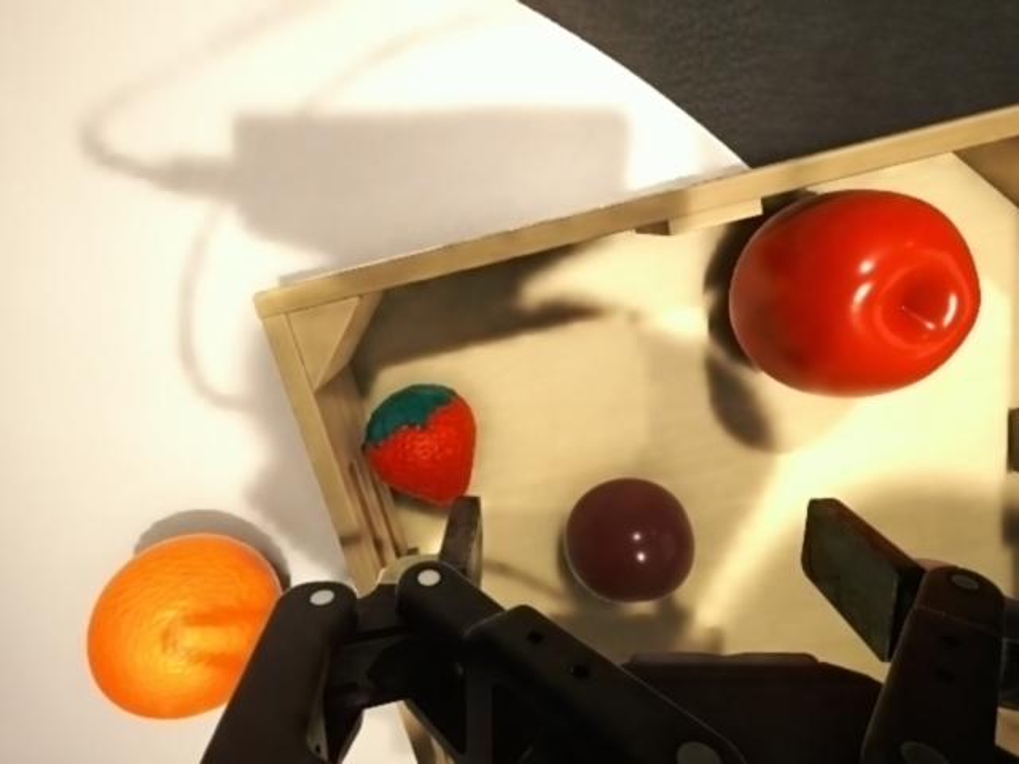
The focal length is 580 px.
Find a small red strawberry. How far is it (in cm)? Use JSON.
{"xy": [430, 430], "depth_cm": 21.9}
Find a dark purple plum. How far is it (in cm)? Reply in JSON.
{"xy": [645, 529], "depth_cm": 22.1}
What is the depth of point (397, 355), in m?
0.247
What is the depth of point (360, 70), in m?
0.223
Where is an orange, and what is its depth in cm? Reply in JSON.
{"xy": [177, 624], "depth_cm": 21.3}
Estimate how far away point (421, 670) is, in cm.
10.7
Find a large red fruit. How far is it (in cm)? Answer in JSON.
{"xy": [815, 277], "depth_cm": 18.0}
